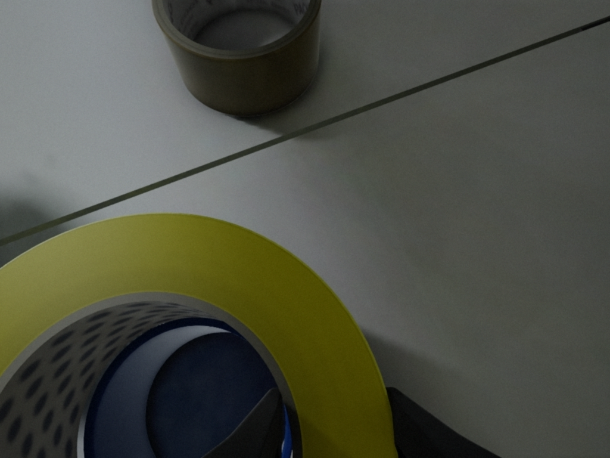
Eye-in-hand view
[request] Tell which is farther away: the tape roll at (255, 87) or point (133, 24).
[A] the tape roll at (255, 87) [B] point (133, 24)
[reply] B
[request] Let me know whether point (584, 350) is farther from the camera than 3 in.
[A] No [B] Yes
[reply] B
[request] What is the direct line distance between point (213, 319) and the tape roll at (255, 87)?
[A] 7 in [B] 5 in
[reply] B
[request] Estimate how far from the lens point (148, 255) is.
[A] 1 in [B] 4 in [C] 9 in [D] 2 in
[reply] B
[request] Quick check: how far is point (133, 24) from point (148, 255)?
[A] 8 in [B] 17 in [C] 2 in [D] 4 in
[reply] A
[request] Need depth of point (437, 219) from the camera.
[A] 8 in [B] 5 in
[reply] A
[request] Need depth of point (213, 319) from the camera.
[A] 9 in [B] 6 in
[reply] B
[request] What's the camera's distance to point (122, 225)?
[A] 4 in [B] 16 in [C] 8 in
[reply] A
